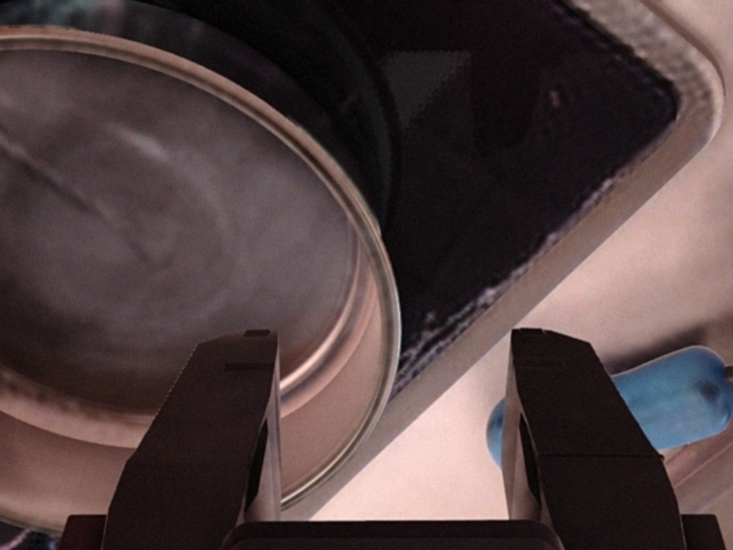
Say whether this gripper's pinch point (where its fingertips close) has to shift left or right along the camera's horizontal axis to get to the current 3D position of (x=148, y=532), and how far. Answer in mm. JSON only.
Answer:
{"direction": "left", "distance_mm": 27}

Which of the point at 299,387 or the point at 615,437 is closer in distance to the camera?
the point at 615,437

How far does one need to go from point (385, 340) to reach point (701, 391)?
0.063 meters

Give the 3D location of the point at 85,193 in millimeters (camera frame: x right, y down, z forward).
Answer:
(-49, -14, 205)

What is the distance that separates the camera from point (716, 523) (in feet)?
0.431

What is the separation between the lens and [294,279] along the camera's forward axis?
0.213 meters

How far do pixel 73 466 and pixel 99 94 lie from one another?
0.074m

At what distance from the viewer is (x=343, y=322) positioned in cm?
21.7

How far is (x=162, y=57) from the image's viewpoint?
160 mm

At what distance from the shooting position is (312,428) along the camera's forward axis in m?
0.213

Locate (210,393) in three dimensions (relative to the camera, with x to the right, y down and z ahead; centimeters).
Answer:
(-2.0, 1.5, 14.9)

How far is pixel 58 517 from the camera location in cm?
21.3

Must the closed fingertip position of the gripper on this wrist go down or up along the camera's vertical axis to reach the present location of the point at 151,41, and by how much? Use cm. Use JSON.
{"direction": "up", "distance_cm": 4.9}

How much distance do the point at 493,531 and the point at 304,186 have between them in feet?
0.376

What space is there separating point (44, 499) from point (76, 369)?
2.6 centimetres

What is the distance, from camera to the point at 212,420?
14.4 cm

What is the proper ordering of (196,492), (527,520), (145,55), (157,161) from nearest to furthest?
(527,520)
(196,492)
(145,55)
(157,161)

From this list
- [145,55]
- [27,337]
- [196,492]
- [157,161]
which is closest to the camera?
[196,492]

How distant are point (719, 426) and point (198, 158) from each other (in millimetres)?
106

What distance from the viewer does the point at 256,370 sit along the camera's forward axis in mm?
154

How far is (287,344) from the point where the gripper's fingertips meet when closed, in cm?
5.6

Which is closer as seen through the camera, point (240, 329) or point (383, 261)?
point (383, 261)

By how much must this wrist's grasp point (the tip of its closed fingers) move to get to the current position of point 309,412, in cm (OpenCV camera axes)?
(-1.5, 1.1, 4.9)

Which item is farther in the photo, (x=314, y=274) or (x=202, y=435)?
(x=314, y=274)

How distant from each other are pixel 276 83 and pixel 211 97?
0.018 m

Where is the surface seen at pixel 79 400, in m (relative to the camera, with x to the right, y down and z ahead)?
(-0.056, 0.025, 0.231)

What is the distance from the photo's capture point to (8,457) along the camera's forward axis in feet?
0.718
